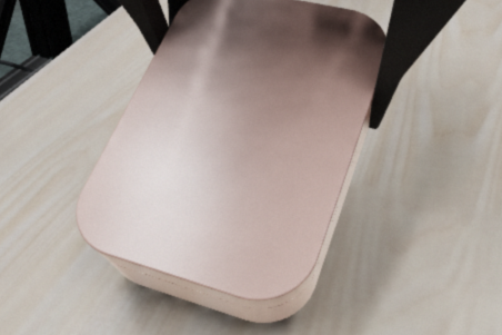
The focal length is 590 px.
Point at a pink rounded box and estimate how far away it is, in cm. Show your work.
Pixel: (259, 111)
Endpoints: (126, 107), (350, 182)
Apparent size = √((350 − 126)² + (182 − 107)²) = 236 px
Real size ≈ 8.8 cm
Depth = focal length × real size ÷ apparent size = 590 × 8.8 ÷ 236 = 22.0 cm
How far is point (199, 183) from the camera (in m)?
0.205
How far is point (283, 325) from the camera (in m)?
0.225
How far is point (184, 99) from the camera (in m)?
0.222
